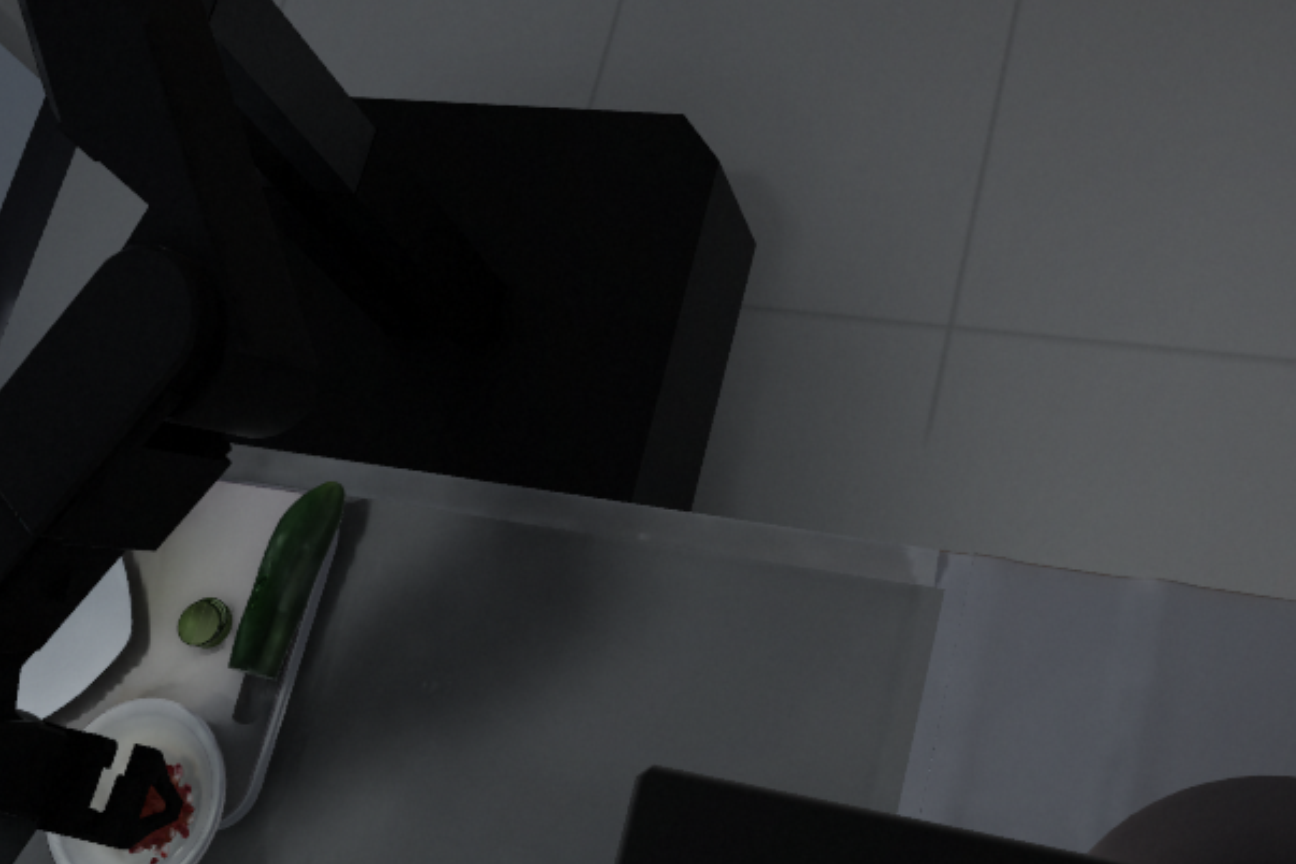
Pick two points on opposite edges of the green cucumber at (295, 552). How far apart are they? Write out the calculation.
Real size: about 15.5 cm
Edges: (247, 674), (325, 481)
Apparent size = sqrt((325 - 247)^2 + (674 - 481)^2) = 208 px
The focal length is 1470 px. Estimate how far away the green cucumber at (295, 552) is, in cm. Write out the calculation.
Depth = focal length * real size / apparent size = 1470 * 15.5 / 208 = 109.5 cm
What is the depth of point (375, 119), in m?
1.969
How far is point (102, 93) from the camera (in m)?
0.810
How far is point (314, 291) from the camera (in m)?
1.904
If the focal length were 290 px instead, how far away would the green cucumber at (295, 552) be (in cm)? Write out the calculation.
Depth = focal length * real size / apparent size = 290 * 15.5 / 208 = 21.6 cm
